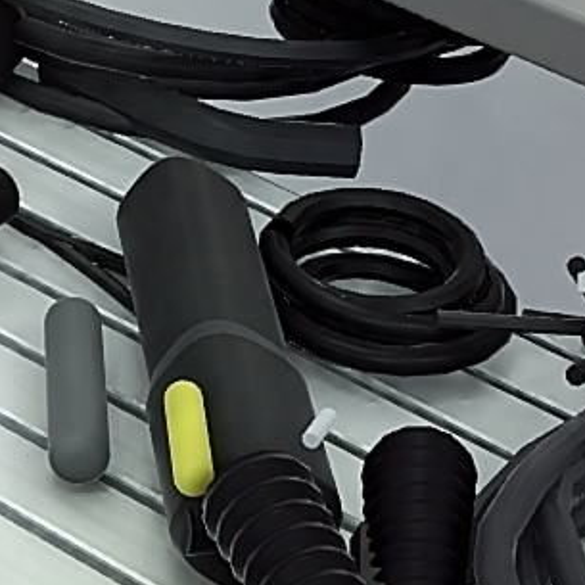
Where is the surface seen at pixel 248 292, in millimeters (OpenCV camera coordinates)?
(-12, 0, 633)

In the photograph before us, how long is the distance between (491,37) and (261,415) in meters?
0.20

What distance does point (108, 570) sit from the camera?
0.58m

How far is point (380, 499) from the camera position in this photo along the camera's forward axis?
1.802 feet

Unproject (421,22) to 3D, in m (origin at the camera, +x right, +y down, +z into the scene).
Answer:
(0.042, -0.089, 0.800)

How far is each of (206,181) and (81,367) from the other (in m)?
0.08

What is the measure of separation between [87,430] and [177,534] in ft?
0.16

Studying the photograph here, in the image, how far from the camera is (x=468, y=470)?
22.07 inches

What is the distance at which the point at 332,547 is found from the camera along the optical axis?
529 millimetres

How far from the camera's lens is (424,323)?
0.66 m

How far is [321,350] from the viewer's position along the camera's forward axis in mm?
660

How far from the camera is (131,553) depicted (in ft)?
1.92

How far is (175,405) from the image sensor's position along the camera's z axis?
1.871 ft

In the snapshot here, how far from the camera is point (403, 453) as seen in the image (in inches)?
21.93

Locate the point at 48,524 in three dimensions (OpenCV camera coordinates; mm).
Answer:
(-60, 57, 590)

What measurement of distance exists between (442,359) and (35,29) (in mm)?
192
